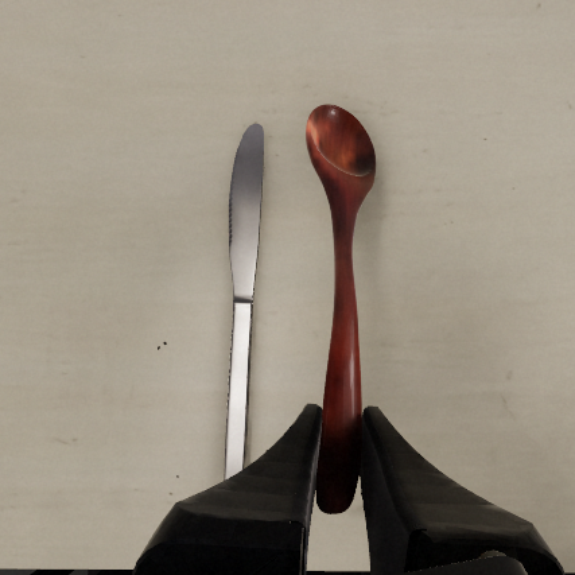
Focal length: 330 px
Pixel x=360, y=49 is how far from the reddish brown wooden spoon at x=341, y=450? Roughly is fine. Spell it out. twenty-two centimetres
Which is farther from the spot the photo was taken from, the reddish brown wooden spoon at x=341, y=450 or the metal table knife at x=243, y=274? the metal table knife
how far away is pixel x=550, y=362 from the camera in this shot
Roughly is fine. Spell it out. seventeen centimetres
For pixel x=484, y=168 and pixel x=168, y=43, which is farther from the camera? pixel x=168, y=43
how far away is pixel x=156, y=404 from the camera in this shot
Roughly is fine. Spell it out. twenty centimetres
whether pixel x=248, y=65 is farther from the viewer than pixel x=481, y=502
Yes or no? yes
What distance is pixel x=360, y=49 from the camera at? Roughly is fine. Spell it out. twenty-two centimetres
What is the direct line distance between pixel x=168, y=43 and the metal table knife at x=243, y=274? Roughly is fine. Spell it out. fourteen centimetres
